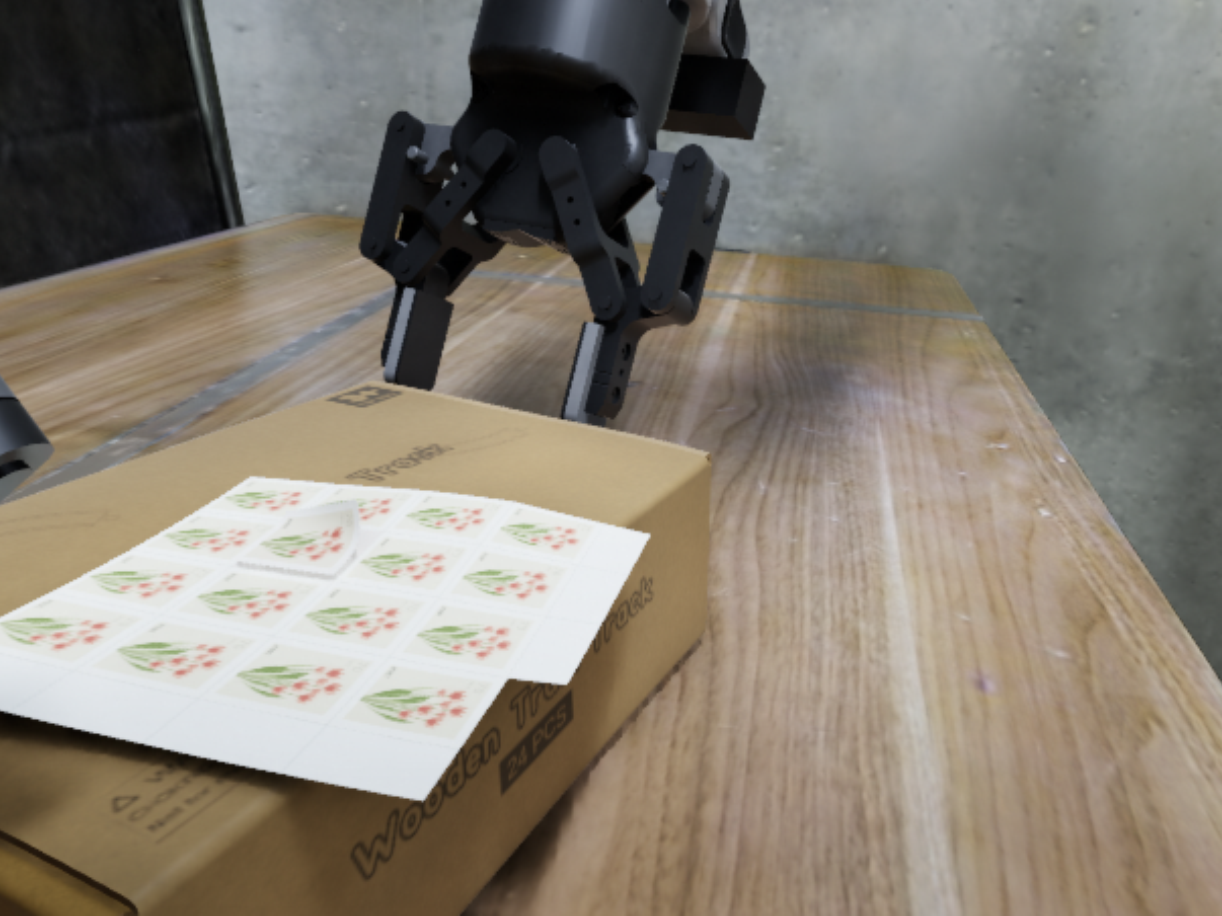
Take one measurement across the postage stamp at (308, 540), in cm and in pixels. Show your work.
Physical size ≈ 2.6 cm
Edge pixels: (243, 550), (360, 533)
Apparent size = sqrt((360 - 243)^2 + (550 - 533)^2) = 118 px
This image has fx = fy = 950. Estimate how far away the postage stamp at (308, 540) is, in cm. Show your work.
Depth = focal length * physical size / apparent size = 950 * 2.6 / 118 = 20.9 cm
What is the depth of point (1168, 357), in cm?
105.8
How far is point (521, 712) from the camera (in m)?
0.23
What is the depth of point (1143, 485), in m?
1.11
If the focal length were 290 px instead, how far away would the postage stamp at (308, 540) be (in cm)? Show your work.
Depth = focal length * physical size / apparent size = 290 * 2.6 / 118 = 6.4 cm
